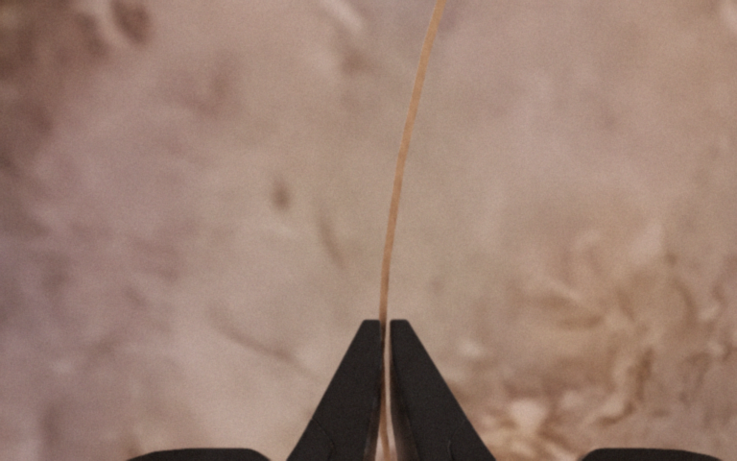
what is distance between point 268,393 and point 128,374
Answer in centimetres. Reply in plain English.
Around 7.4cm, point to point.
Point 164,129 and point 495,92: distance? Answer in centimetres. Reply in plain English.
Somewhere around 13.0cm.
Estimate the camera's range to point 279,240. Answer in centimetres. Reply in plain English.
That's 27.9cm.
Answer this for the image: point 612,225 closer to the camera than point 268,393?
yes
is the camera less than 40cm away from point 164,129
yes
